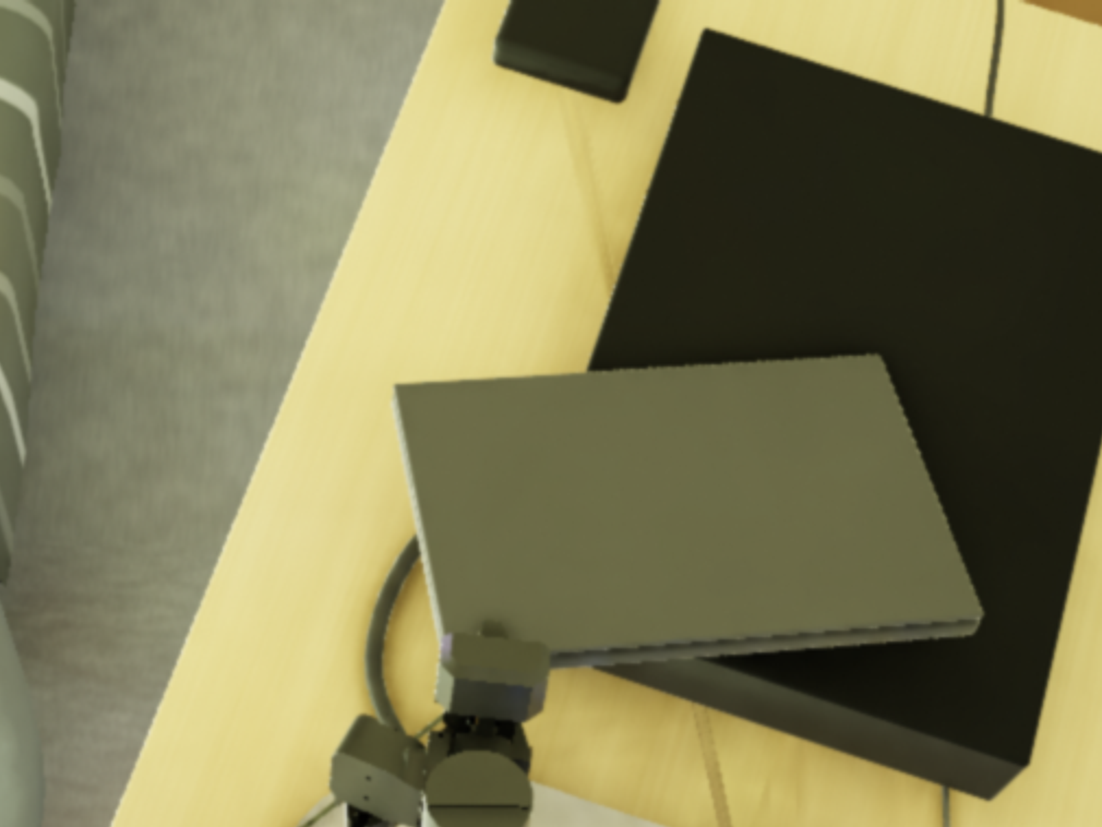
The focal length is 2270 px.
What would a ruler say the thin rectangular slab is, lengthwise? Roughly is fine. 0.3 m
